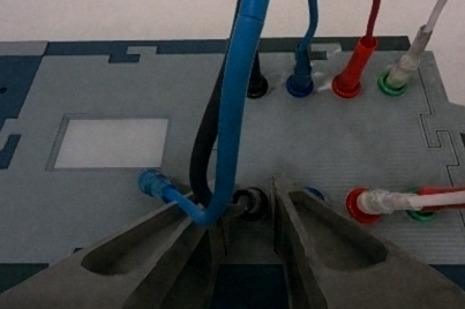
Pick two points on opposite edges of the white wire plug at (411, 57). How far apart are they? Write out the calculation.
True size ~ 3.1 cm
Opposite edges: (392, 87), (430, 30)
Apparent size = sqrt((430 - 392)**2 + (87 - 30)**2) = 69 px
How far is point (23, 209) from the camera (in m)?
0.106
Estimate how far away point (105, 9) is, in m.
0.271
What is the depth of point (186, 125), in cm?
11.9
